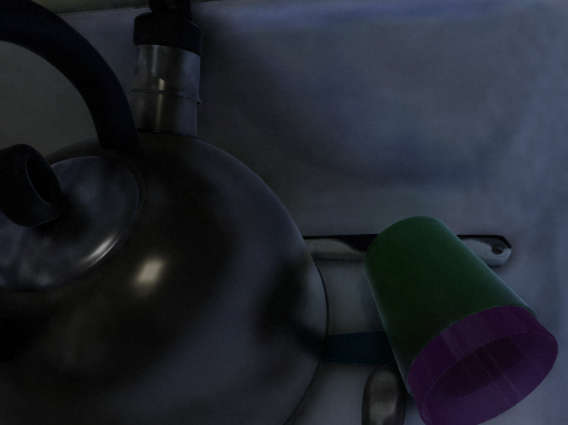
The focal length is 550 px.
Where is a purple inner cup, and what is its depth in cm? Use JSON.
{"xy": [471, 359], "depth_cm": 32.2}
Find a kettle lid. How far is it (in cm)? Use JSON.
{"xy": [68, 200], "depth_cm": 24.2}
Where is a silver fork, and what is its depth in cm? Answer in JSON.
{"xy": [389, 407], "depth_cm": 31.3}
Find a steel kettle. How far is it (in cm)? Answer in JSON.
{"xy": [163, 392], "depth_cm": 23.4}
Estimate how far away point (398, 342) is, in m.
0.283
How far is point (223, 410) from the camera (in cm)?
25.6
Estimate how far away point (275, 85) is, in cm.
33.5
